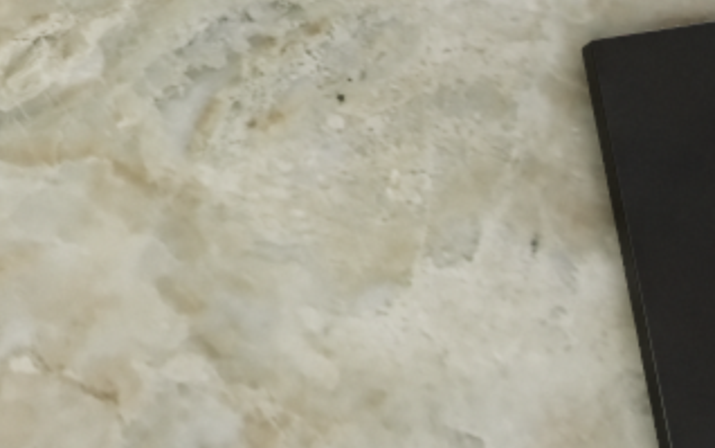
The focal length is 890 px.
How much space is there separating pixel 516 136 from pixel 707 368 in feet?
0.315

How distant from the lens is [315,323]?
0.278 metres

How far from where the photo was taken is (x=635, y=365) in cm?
29.0

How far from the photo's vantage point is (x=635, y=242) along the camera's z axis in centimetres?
28.4

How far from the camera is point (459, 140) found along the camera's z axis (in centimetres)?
29.0

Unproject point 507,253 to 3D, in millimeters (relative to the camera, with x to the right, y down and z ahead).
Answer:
(48, 10, 289)

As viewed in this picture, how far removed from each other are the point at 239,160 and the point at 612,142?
119 millimetres

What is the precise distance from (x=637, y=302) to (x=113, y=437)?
0.170m

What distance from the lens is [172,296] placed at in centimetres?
27.3

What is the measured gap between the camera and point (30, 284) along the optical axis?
268 millimetres

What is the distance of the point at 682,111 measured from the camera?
291 mm

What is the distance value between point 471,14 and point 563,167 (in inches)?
2.31

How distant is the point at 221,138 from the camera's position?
0.920ft

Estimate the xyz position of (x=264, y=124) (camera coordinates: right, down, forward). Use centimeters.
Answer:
(-3.0, -3.1, 28.2)
